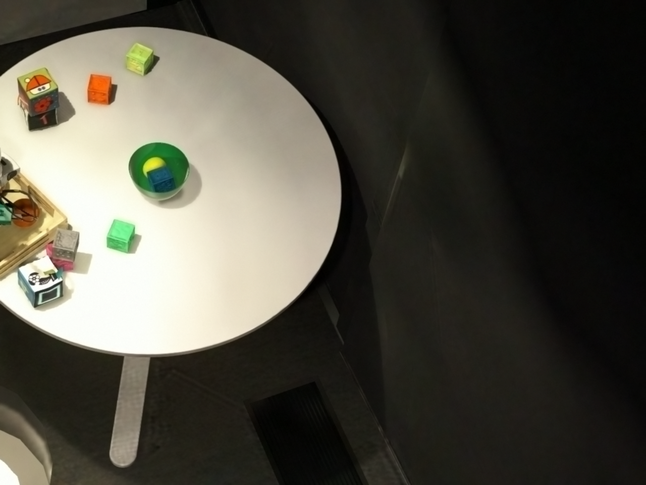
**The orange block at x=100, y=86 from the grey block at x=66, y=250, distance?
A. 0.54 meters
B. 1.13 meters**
A

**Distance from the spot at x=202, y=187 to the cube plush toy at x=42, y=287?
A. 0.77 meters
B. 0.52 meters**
B

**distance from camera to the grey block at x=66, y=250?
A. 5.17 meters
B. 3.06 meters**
B

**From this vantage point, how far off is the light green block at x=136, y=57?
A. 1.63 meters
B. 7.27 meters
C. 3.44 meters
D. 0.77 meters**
C

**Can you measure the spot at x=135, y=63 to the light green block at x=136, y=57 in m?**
0.02 meters

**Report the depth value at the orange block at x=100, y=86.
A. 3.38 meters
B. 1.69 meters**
A

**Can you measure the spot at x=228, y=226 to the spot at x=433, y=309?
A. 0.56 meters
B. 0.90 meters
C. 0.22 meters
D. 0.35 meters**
A

